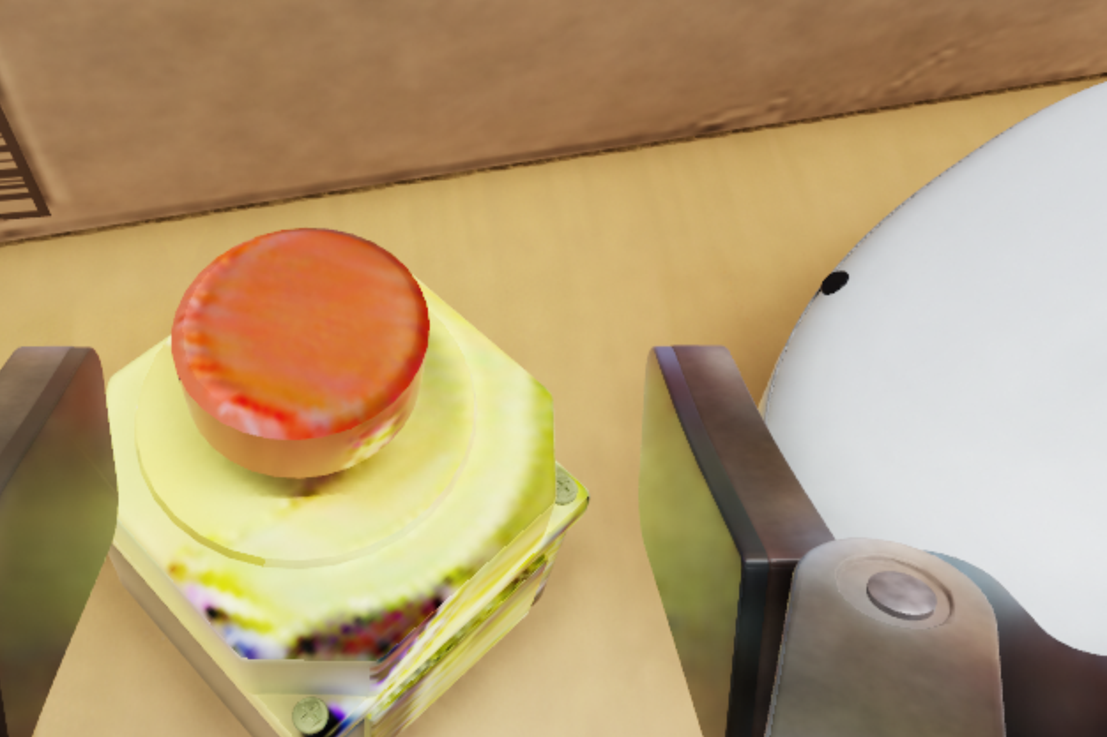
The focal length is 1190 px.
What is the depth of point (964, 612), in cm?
7.2
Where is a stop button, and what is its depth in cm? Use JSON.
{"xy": [358, 508], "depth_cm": 19.4}
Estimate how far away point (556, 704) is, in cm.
24.7
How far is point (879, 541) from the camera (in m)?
0.08
